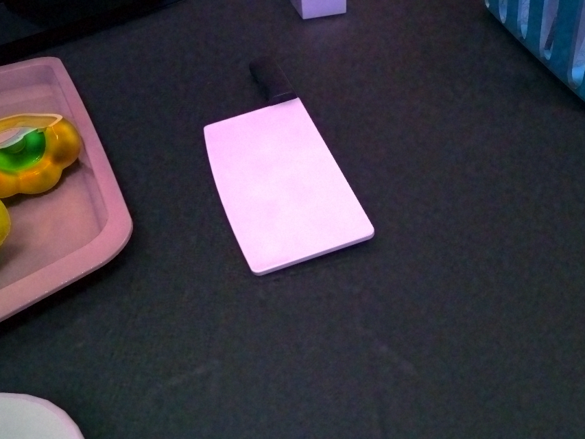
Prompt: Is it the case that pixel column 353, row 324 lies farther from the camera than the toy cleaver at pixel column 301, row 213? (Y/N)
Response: N

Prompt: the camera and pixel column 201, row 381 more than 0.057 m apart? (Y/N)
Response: Y

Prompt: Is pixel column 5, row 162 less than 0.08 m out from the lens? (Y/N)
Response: N

